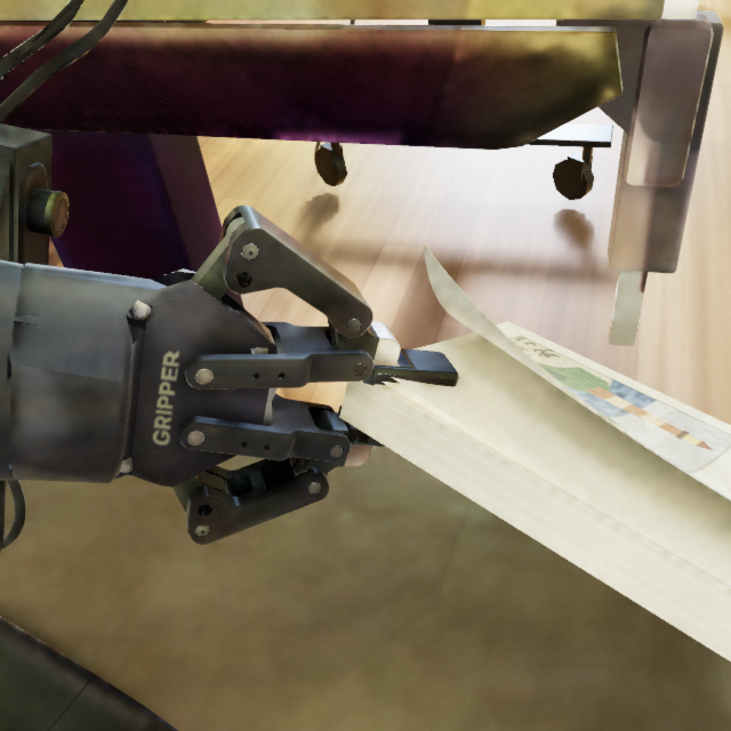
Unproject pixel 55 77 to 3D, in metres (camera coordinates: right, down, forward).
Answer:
(-0.158, -0.147, 0.399)

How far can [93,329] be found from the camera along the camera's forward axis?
0.24m

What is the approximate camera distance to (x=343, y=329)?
0.28 m

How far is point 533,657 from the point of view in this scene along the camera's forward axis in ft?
1.23

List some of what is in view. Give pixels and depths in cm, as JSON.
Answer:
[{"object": "paperback book", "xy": [572, 454], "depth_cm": 27.7}]

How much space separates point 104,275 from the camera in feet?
0.86

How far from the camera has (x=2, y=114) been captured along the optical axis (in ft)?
0.99

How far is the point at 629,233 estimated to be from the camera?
0.41 metres

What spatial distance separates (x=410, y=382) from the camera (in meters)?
0.30

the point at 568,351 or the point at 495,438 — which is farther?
the point at 568,351

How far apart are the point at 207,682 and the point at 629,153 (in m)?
0.34

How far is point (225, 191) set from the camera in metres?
1.79

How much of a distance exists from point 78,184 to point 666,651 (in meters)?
0.41

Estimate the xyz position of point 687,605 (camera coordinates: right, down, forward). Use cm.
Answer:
(9.8, 7.4, 23.1)

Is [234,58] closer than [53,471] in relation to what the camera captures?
No

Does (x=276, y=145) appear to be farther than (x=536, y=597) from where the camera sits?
Yes

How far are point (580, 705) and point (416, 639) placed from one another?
0.09m

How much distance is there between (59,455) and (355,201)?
59.30 inches
